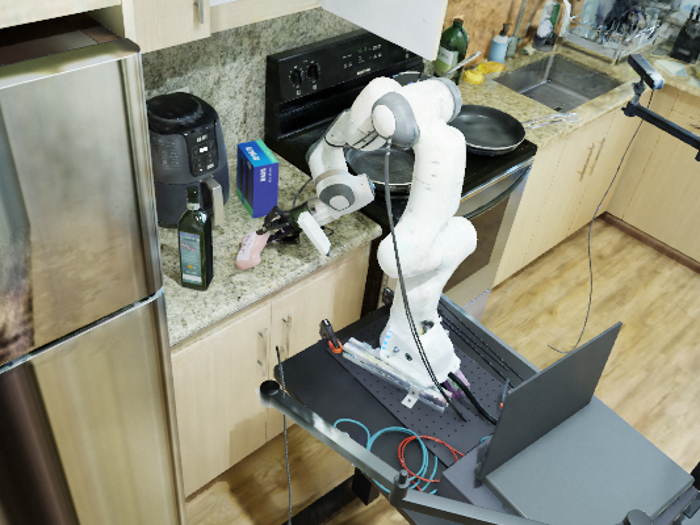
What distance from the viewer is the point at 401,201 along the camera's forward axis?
7.120 ft

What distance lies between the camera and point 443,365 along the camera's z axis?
1.75 m

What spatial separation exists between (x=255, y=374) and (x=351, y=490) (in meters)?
0.56

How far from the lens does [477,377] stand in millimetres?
1845

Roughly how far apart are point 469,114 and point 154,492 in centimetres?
173.1

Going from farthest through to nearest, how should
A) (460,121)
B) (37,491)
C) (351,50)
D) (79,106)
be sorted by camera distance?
(460,121) > (351,50) > (37,491) > (79,106)

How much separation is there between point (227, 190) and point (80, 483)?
94.1 cm

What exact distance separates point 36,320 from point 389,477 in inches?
26.01

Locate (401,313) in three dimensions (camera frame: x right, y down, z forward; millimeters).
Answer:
(127, 126, 1712)

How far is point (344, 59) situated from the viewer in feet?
7.84

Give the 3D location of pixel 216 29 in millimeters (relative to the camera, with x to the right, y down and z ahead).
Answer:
(-335, -583, 1702)

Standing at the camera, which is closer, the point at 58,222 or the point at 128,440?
the point at 58,222

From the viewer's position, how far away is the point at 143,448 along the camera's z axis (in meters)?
1.59

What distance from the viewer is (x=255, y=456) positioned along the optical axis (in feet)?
8.28

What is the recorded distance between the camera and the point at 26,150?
3.252ft

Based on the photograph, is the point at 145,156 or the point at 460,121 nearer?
the point at 145,156

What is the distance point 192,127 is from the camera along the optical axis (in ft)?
6.11
